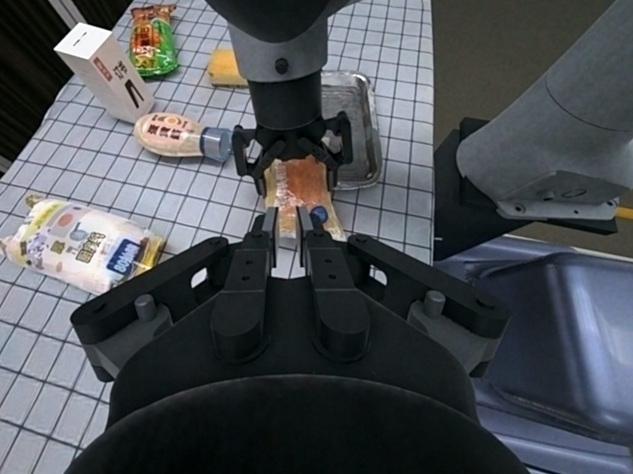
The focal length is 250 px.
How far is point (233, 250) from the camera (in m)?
0.115
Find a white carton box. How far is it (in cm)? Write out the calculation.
Location: (120, 82)
Edges: (89, 89), (127, 56)
Span in the image = √((127 − 89)² + (89 − 56)²) = 50 px
Real span ≈ 8.5 cm
Distance = focal length × real span / span in the image = 250 × 8.5 / 50 = 42.5 cm
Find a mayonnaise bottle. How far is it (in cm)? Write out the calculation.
Location: (177, 142)
Edges: (166, 155), (173, 113)
Span in the image = √((173 − 166)² + (155 − 113)²) = 43 px
Real span ≈ 7.1 cm
Distance = focal length × real span / span in the image = 250 × 7.1 / 43 = 41.3 cm
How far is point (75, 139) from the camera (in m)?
0.461
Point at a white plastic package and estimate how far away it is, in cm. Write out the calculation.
Location: (65, 242)
Edges: (65, 281), (93, 208)
Span in the image = √((93 − 65)² + (281 − 208)²) = 78 px
Real span ≈ 10.0 cm
Distance = focal length × real span / span in the image = 250 × 10.0 / 78 = 32.1 cm
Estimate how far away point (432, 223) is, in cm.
38.2
